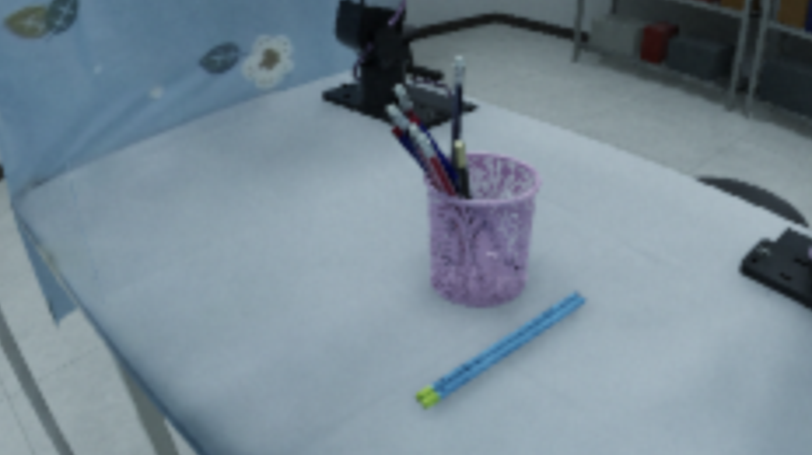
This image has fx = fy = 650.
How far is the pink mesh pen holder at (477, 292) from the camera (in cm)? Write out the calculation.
Real size ≈ 12.8 cm
Edge pixels: (483, 150), (483, 308)
Size in pixels = 308 - 150 = 158 px
Distance = focal length × real size / size in pixels = 650 × 12.8 / 158 = 52.7 cm
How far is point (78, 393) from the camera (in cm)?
145.6
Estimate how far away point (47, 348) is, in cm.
158.9
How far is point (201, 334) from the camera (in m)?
0.482
